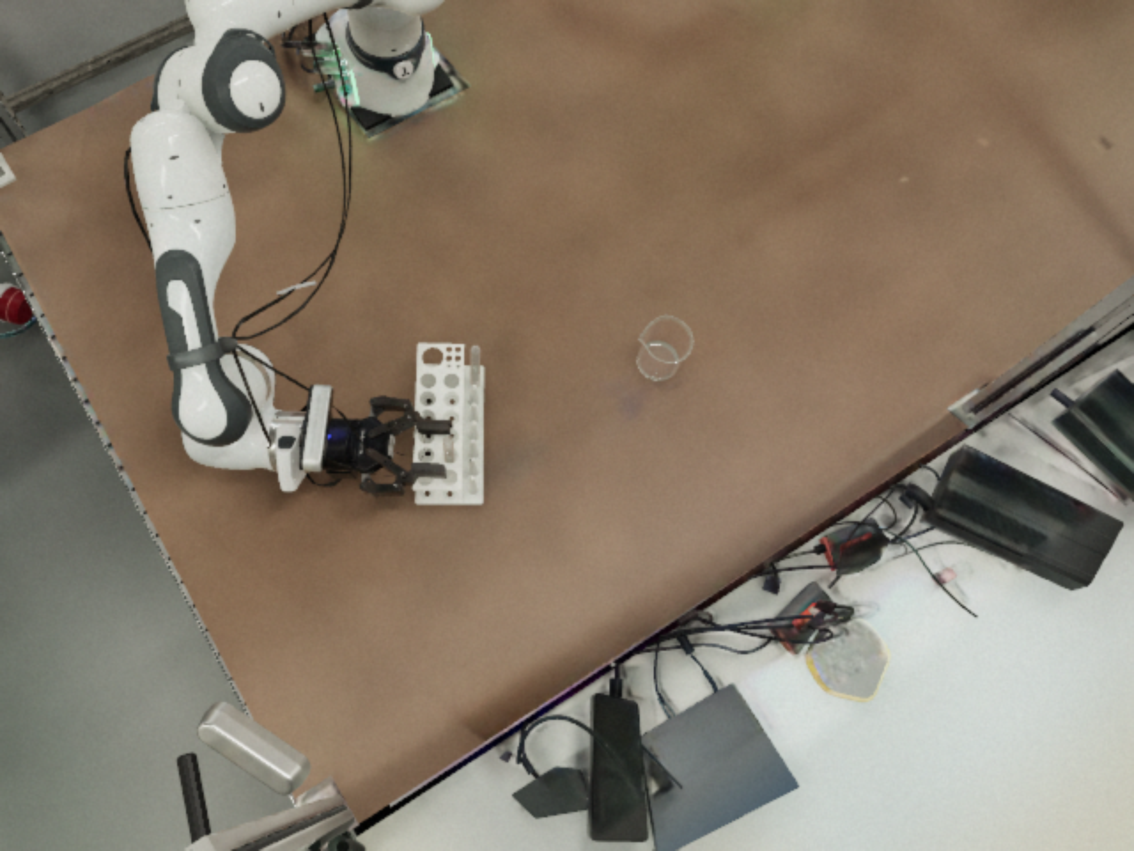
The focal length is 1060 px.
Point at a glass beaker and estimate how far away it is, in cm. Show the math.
Position in the image: (660, 351)
Opposite edges: (643, 333), (681, 362)
Span in pixels = sqrt((681 - 643)**2 + (362 - 333)**2) = 48 px
Actual span ~ 7.5 cm
Distance from the camera = focal length * actual span / span in pixels = 1060 * 7.5 / 48 = 165.6 cm
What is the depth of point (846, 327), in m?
1.75
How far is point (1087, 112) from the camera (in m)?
1.92
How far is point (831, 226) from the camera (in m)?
1.80
